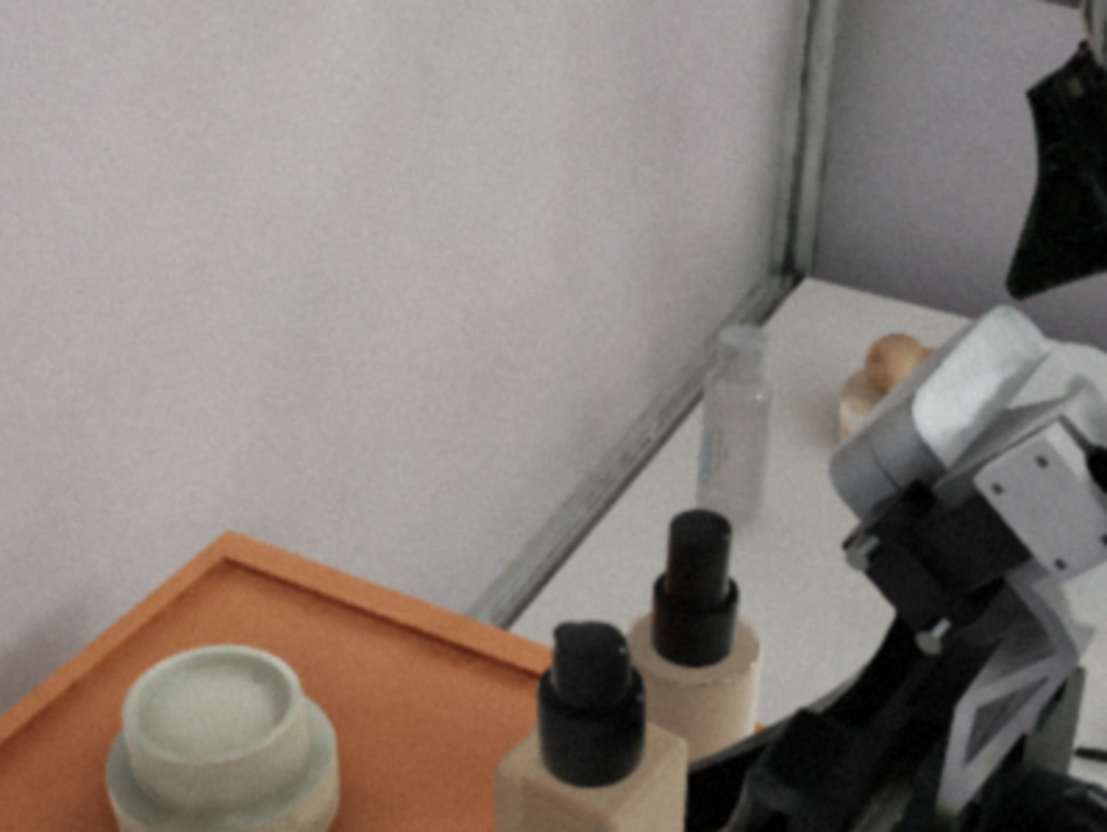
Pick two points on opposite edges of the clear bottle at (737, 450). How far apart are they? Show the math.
True size ≈ 3.8 cm
Endpoints: (701, 447), (770, 453)
Size in pixels = sqrt((770 - 701)^2 + (453 - 447)^2) = 69 px
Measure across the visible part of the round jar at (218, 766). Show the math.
True size ≈ 6.1 cm
Endpoints: (105, 766), (336, 766)
Size in pixels = 336 - 105 = 231 px
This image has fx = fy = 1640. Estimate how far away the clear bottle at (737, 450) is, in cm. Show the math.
Distance = focal length * true size / size in pixels = 1640 * 3.8 / 69 = 90.3 cm
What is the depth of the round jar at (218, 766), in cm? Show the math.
Distance = focal length * true size / size in pixels = 1640 * 6.1 / 231 = 43.3 cm
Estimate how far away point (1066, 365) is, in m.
0.270
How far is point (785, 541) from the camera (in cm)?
93.5
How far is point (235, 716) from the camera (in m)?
0.435
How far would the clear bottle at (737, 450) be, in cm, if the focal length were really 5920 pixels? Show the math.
Distance = focal length * true size / size in pixels = 5920 * 3.8 / 69 = 326.0 cm
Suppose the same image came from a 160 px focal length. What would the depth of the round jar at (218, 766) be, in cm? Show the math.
Distance = focal length * true size / size in pixels = 160 * 6.1 / 231 = 4.2 cm
